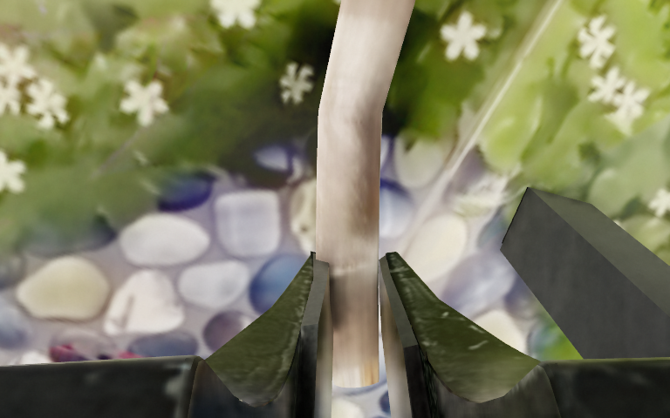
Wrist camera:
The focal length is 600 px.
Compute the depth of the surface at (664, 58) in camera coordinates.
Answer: ~323mm
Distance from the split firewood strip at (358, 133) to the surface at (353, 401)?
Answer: ~310mm
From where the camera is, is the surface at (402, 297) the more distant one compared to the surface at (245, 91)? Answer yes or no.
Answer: no
